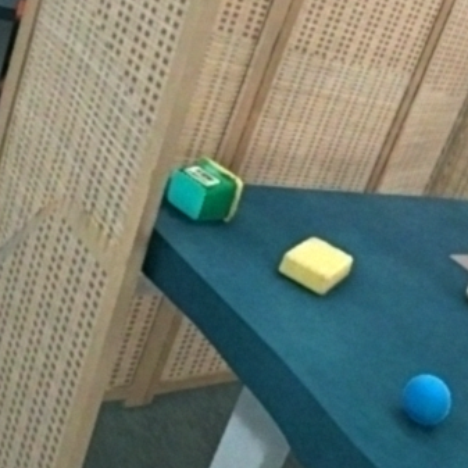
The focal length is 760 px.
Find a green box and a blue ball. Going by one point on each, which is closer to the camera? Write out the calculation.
Green box: pixel (203, 185), depth ≈ 106.9 cm
Blue ball: pixel (428, 399), depth ≈ 78.4 cm
Depths: 78.4 < 106.9
Closer to the camera: blue ball
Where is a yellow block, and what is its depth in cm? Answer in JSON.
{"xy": [313, 268], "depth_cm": 100.1}
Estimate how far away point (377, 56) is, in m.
1.803
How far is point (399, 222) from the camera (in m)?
1.431
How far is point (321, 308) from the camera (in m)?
0.972
